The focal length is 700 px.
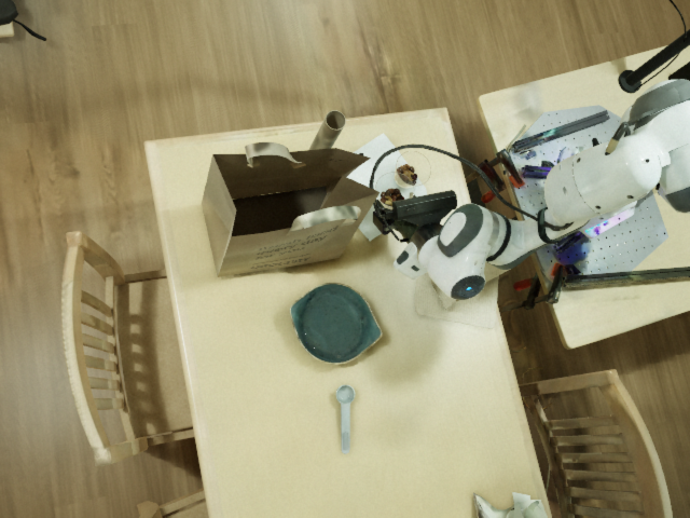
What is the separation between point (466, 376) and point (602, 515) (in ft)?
1.71

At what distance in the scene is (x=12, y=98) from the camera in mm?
2312

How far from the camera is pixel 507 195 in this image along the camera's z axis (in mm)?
2667

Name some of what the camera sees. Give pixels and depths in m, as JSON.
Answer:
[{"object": "brown paper shopping bag", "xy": [322, 217], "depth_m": 1.208}, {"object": "wooden chair", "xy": [606, 379], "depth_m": 1.629}, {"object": "blue bowl", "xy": [323, 327], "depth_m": 1.582}]

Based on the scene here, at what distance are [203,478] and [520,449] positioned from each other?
0.73m

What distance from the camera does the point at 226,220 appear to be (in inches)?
57.05

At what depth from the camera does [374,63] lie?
2.66 m

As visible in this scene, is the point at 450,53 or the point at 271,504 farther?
the point at 450,53

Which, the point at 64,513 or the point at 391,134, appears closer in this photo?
the point at 391,134

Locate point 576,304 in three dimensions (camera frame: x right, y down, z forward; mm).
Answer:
(579, 115, 1750)

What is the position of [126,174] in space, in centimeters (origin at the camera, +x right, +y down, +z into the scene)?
(-73.3, -28.4, 234.5)

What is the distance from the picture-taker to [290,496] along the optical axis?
1.50 metres

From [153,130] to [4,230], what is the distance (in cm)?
57.9

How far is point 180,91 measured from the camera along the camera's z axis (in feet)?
8.05

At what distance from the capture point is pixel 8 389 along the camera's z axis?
2115mm

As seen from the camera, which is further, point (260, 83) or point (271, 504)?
point (260, 83)

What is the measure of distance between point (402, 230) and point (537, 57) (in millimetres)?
1691

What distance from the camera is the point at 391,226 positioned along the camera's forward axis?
1498 millimetres
